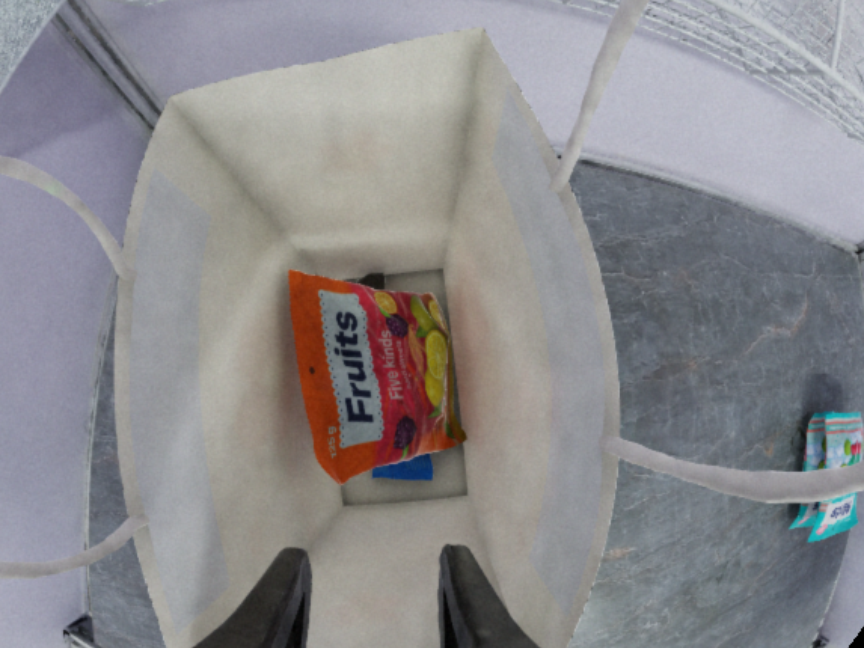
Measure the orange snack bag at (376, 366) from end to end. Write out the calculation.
Physical span: about 12.5 cm
Endpoints: (363, 284), (392, 464)
Span in pixels = sqrt((392 - 363)^2 + (464 - 284)^2) = 182 px
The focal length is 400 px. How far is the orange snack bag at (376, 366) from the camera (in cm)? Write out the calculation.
Distance = focal length * physical span / span in pixels = 400 * 12.5 / 182 = 27.5 cm
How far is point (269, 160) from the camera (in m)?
0.17
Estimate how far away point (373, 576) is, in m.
0.17
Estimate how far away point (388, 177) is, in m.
0.20
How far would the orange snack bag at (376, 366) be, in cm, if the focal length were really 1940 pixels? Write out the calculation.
Distance = focal length * physical span / span in pixels = 1940 * 12.5 / 182 = 133.2 cm
